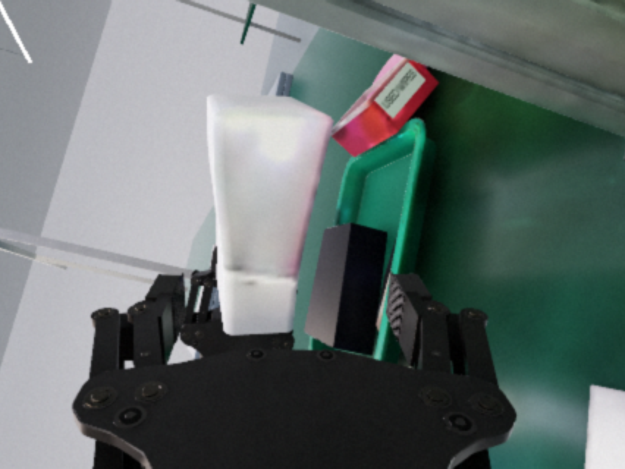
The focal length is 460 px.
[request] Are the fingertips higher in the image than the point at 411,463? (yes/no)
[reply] yes
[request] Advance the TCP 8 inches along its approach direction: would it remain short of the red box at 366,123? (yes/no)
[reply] yes
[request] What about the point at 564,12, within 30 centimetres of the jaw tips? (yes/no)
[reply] yes
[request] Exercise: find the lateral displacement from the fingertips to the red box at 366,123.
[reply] 3.7 inches right
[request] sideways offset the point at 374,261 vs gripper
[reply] 4.2 inches right
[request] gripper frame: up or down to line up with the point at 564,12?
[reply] up
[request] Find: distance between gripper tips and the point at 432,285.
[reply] ~11.5 inches
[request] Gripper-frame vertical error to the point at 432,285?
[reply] 4.6 inches down
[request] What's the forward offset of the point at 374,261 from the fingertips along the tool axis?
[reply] ~12.7 inches
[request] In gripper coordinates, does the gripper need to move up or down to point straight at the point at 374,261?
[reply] down
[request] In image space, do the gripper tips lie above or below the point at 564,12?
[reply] below
